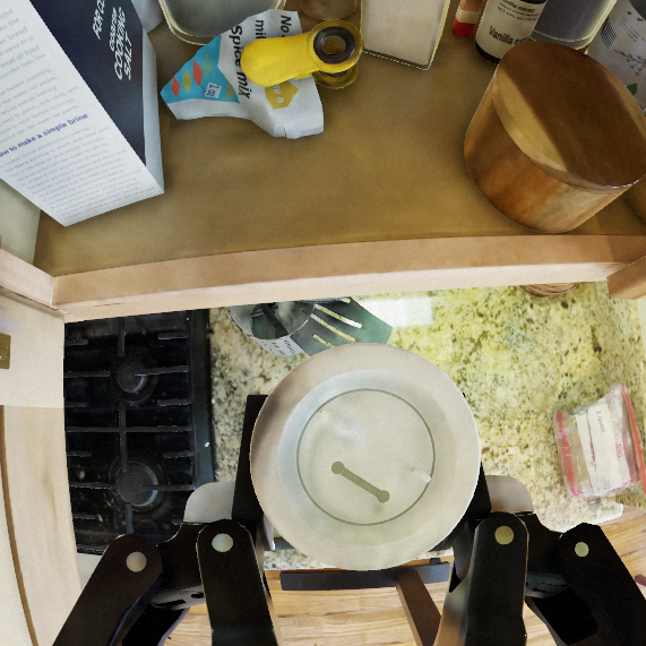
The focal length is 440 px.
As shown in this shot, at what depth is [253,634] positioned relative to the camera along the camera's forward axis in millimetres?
63

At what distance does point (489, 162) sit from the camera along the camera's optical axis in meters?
0.212

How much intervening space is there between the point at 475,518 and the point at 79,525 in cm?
86.9

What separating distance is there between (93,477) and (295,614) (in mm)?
1172

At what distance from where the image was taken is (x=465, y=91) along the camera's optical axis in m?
0.254

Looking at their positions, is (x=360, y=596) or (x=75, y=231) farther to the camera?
(x=360, y=596)

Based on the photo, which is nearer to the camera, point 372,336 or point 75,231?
point 75,231

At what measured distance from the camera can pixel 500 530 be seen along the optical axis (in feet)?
0.263

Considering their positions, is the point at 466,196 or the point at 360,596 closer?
the point at 466,196

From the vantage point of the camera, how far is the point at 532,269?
0.761 feet

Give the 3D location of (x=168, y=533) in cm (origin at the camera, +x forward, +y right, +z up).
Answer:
(69.9, -28.3, -38.1)

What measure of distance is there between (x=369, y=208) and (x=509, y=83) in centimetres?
10.3

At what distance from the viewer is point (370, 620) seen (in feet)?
4.734

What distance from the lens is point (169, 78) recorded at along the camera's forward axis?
26.2 cm

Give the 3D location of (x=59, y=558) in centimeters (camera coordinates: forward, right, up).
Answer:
(19.1, -14.9, -13.2)

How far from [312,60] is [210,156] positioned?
0.084m

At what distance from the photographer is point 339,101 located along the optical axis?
0.253 meters
